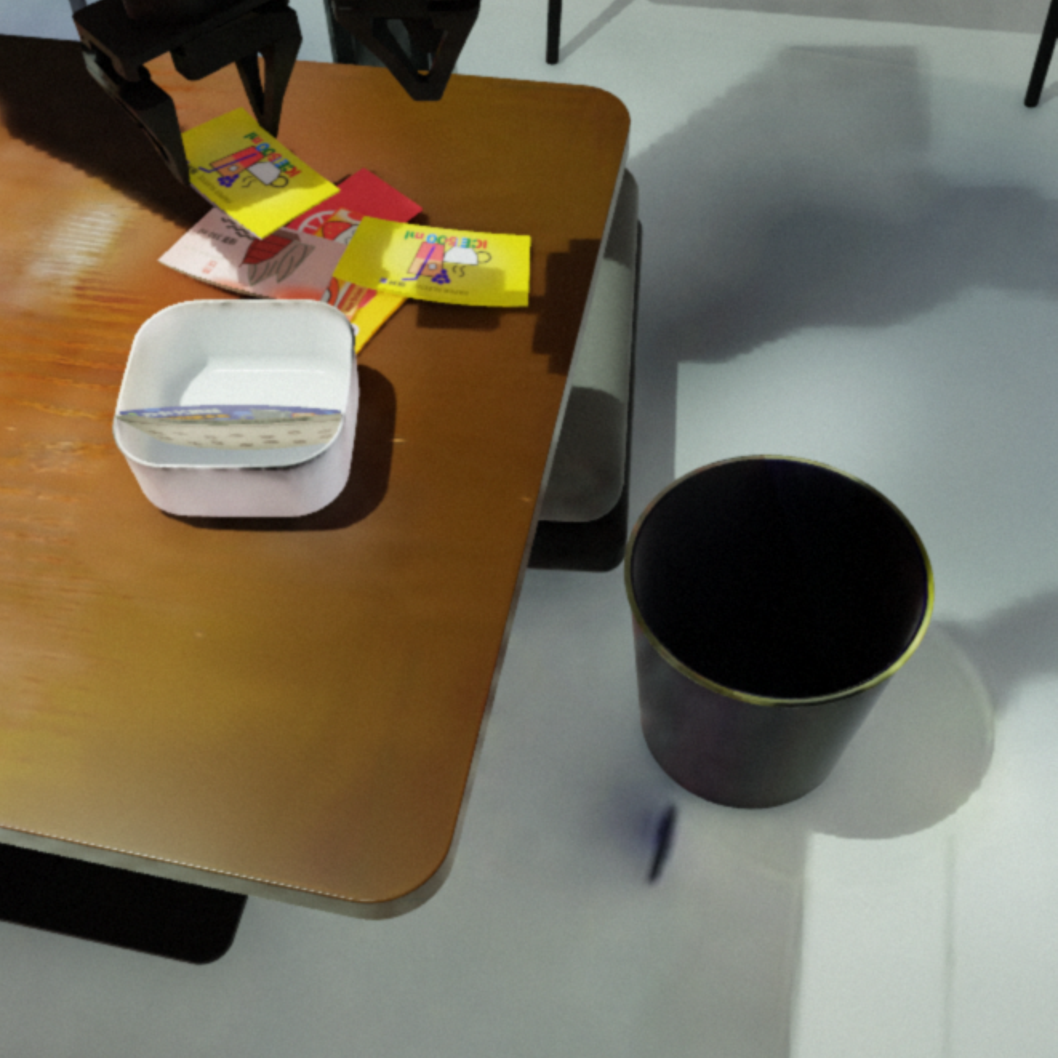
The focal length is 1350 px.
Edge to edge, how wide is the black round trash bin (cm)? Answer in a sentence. In reality, the black round trash bin is 24.2 cm wide.
